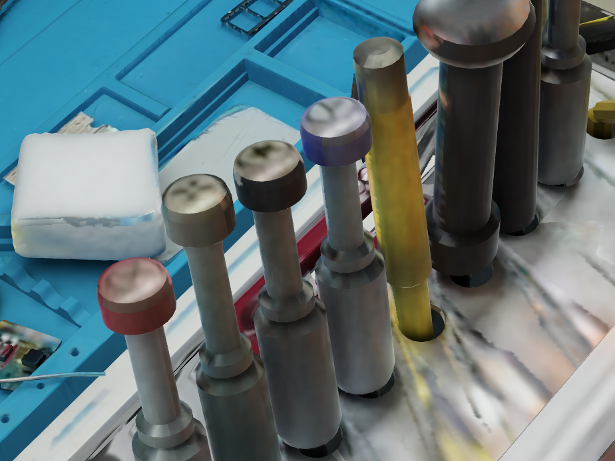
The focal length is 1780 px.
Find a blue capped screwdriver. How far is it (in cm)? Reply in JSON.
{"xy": [342, 138], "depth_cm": 36.1}
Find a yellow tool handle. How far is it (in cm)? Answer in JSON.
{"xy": [389, 194], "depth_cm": 39.3}
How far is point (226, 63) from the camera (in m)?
0.609
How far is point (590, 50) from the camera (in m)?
0.493
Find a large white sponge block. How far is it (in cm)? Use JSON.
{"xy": [56, 209], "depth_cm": 54.2}
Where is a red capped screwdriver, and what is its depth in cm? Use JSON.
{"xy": [140, 297], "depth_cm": 33.3}
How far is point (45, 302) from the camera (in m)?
0.553
